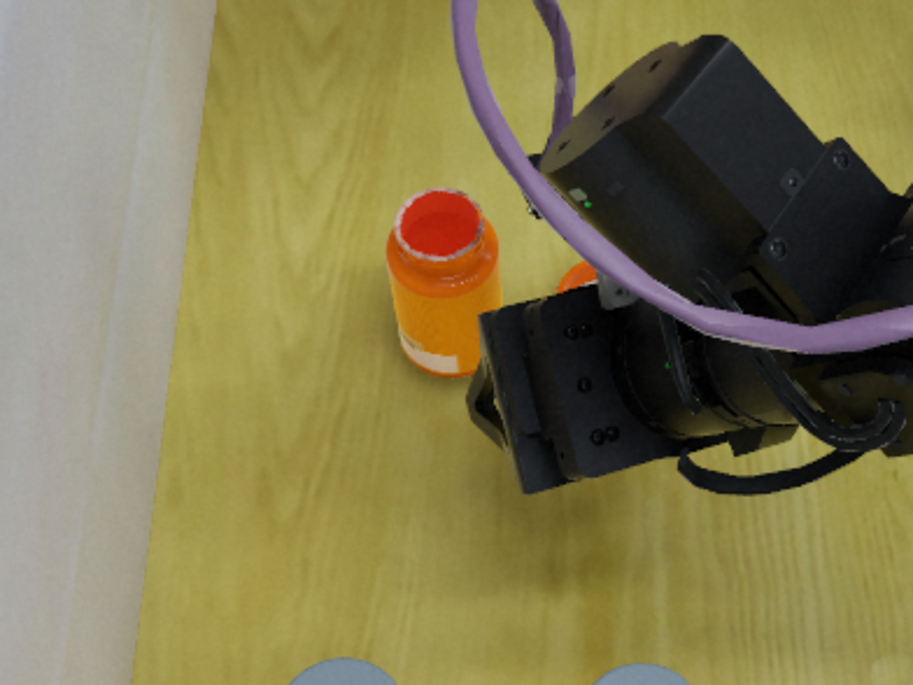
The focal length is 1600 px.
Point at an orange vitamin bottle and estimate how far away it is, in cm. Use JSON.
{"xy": [429, 273], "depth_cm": 71.5}
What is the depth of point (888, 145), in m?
0.864
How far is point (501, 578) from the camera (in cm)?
73.4
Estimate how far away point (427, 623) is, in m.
0.723
